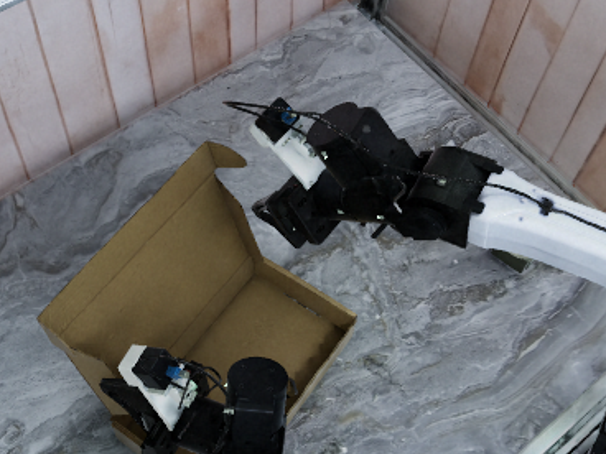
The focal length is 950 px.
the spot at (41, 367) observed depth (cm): 119.0
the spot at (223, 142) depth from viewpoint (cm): 137.3
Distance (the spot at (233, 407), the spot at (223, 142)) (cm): 55.5
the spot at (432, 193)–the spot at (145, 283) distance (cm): 38.9
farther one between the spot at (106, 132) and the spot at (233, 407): spot at (106, 132)
